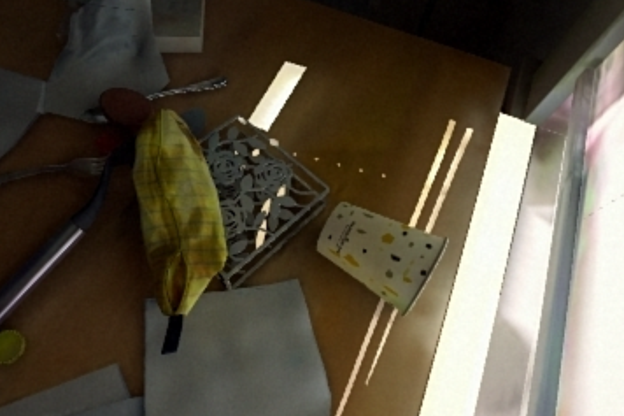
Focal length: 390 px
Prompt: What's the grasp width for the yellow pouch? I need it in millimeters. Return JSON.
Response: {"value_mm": 79}

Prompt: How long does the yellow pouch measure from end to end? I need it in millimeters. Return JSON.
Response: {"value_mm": 192}

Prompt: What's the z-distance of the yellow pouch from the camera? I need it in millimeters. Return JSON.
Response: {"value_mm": 377}

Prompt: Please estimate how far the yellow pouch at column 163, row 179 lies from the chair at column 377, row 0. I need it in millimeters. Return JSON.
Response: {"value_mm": 949}

